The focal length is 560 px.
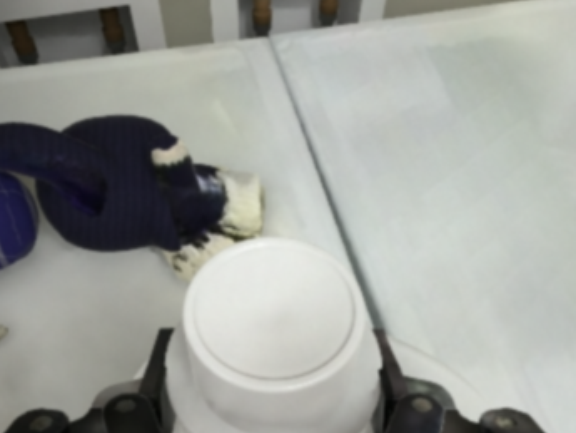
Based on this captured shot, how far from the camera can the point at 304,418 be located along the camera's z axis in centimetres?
13.8

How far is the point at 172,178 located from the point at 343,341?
13.56 inches

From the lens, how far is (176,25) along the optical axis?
0.836 m

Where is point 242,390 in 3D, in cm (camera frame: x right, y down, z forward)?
(-1.0, 4.0, 12.5)

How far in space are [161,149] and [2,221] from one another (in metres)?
0.141

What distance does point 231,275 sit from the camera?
0.146m

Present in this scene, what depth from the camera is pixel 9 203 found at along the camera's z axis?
45.2 cm

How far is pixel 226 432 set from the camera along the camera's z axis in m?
0.143

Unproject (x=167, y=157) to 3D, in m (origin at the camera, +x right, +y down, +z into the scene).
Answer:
(-0.095, -0.045, 0.442)

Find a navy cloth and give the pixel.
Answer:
(96, 166)

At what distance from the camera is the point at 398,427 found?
0.130 metres

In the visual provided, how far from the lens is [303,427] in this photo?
5.57 inches

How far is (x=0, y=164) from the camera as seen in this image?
42.9cm

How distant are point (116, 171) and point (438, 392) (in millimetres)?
355
